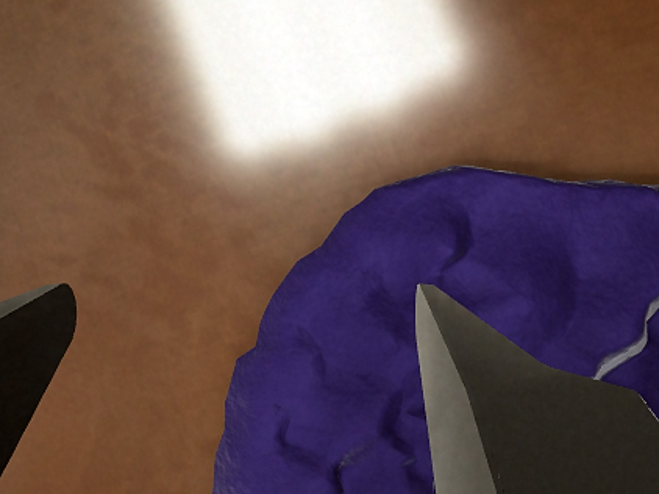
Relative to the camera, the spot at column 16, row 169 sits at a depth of 18 centimeters.
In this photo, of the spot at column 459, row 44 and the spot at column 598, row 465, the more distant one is the spot at column 459, row 44.
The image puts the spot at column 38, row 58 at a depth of 17 centimeters.
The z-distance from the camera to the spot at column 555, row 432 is 4 centimeters.
